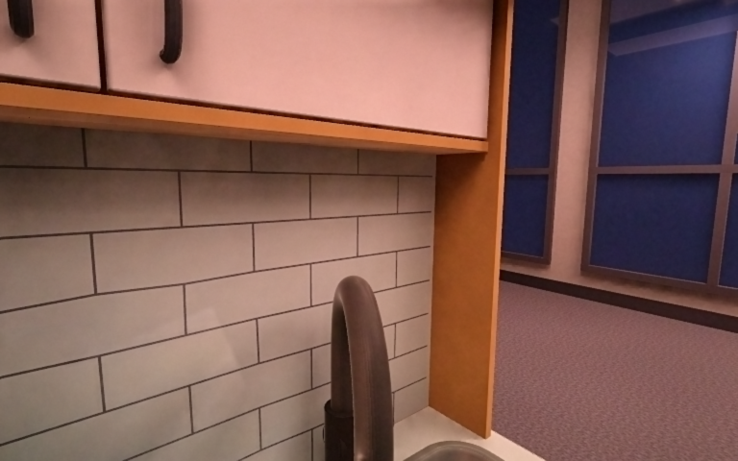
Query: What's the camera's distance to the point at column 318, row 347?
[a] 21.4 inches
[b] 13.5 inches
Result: [b] 13.5 inches
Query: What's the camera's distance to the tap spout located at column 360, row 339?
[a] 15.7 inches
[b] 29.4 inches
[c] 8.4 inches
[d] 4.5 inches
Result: [c] 8.4 inches
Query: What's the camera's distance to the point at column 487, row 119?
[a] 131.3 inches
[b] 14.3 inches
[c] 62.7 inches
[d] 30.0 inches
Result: [b] 14.3 inches
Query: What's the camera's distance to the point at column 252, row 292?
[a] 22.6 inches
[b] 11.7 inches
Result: [b] 11.7 inches
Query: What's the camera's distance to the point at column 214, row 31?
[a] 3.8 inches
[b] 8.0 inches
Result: [b] 8.0 inches
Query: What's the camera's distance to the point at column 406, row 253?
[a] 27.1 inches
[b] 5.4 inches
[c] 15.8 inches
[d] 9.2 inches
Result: [c] 15.8 inches
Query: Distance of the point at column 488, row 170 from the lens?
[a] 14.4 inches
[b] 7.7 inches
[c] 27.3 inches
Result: [a] 14.4 inches
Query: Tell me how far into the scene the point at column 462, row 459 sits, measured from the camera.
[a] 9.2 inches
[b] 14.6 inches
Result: [b] 14.6 inches
